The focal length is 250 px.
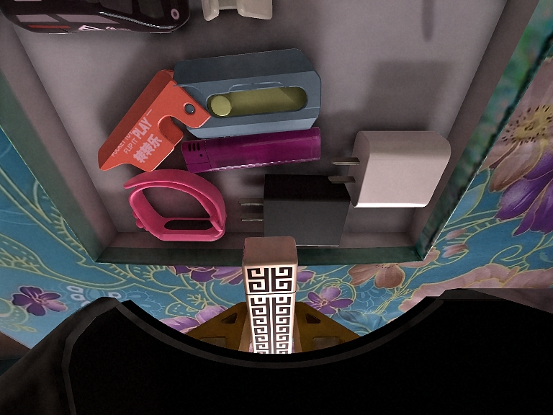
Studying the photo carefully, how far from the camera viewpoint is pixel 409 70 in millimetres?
129

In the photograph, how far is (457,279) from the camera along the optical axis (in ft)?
0.789

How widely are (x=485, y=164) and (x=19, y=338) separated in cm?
48.9

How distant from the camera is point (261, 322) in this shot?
98 mm

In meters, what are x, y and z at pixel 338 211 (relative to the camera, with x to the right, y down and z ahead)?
(0.037, 0.002, 0.147)

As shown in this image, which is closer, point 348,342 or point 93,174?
point 348,342

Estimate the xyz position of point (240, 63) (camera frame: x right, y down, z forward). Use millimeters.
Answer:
(-16, -66, 114)

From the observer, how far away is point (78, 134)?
147 millimetres

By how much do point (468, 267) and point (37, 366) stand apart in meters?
0.292

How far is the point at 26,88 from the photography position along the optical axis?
4.85 inches

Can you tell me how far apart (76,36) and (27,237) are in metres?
0.163

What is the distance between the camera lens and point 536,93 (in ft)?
0.457

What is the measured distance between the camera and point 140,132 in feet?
0.417

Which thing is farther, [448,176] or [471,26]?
[448,176]

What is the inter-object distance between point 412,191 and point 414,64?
0.066 meters

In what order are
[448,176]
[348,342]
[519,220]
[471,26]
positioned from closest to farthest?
[348,342], [471,26], [448,176], [519,220]

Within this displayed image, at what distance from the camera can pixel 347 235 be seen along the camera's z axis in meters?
0.194
